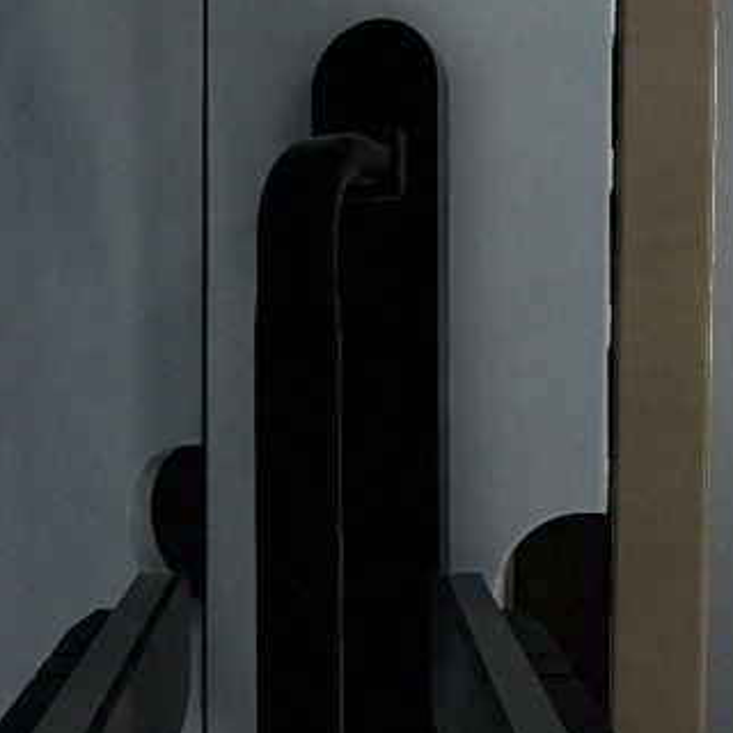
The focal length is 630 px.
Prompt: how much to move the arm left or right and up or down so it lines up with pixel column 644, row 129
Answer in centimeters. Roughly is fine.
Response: Right by 5 centimetres, up by 8 centimetres.

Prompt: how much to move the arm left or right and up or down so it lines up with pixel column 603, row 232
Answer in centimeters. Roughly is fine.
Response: Right by 5 centimetres, up by 6 centimetres.

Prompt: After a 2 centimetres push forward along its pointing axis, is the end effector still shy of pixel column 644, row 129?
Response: No.

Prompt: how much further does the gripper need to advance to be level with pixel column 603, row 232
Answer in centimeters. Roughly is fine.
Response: 1 centimetre.

